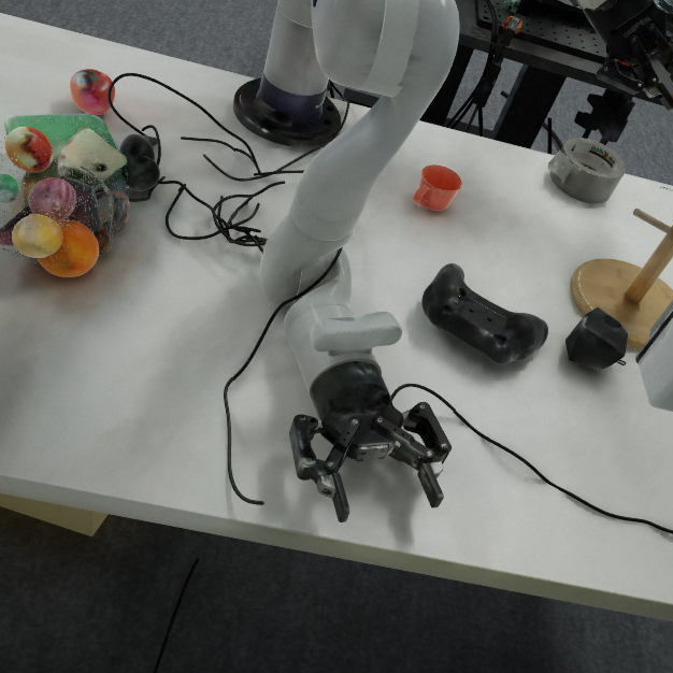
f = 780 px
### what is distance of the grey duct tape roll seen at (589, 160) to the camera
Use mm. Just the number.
1239

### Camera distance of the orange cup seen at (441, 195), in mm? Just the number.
1058

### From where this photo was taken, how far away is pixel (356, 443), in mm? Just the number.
725

